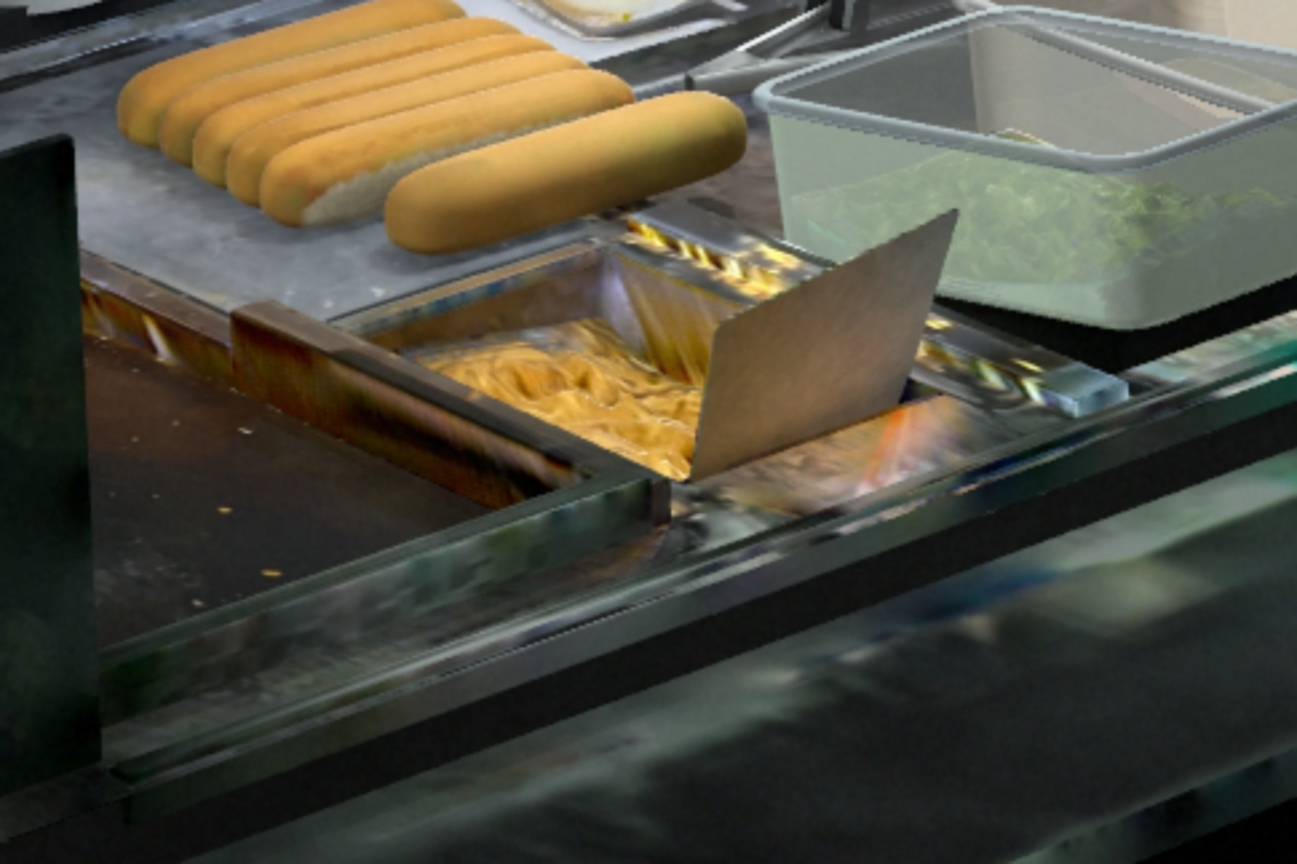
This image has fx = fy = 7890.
- Before the grasp: does the bread roll at 450,207 fit within a 0.2 feet grip aperture? Answer yes or no.
- Yes.
- Camera-to-bread roll at 450,207 range? Give it in feet. A rough figure will do.
- 13 feet.
